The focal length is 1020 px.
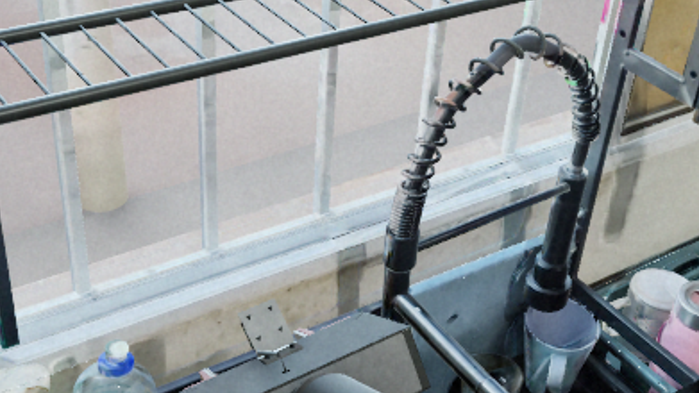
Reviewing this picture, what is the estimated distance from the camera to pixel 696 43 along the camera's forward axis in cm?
92.6

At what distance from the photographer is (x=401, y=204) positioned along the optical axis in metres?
0.861

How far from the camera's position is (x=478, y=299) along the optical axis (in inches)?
42.47

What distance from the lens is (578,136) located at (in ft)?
3.107

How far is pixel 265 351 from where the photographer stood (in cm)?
68.4

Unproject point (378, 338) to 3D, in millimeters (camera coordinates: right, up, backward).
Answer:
(18, -89, -635)

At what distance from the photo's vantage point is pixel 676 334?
3.682 feet

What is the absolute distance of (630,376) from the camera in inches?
46.87

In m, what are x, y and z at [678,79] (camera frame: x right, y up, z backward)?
(0.314, 0.112, -0.955)

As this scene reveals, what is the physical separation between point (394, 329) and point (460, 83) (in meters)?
0.258

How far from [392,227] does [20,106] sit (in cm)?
38.8

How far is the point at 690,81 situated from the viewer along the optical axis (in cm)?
94.2

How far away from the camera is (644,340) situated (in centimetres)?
108.5

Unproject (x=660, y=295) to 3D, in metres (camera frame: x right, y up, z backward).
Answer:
(0.376, -0.119, -1.200)
